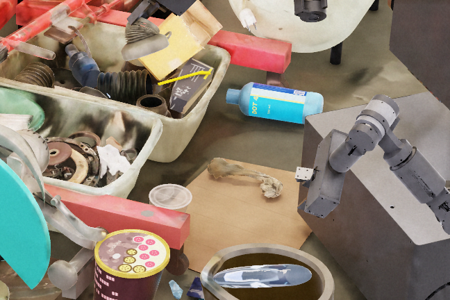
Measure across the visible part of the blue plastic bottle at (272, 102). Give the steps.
Real size: about 22.5 cm
Edge pixels: (238, 97), (322, 110)
Size in the image = sqrt((322 - 238)^2 + (110 - 97)^2) = 85 px
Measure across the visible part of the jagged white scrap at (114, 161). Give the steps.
Real size: about 7.2 cm
Edge pixels: (112, 145), (116, 173)
Size in the image = sqrt((116 - 112)^2 + (173 - 145)^2) = 28 px
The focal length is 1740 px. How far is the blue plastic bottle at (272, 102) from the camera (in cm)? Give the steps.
Depth = focal length * real size / size in the image = 1740 * 22.5 / 85 = 460.6 cm
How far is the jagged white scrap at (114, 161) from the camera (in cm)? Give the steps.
Depth = focal length * real size / size in the image = 1740 * 7.2 / 28 = 447.4 cm
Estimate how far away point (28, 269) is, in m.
3.791
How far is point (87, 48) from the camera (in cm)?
456.6
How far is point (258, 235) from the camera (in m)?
4.179
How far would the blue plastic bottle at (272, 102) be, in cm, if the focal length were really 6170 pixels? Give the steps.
Depth = focal length * real size / size in the image = 6170 * 22.5 / 85 = 1633.2 cm
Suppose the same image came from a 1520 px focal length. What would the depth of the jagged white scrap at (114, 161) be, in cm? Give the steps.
Depth = focal length * real size / size in the image = 1520 * 7.2 / 28 = 390.9 cm
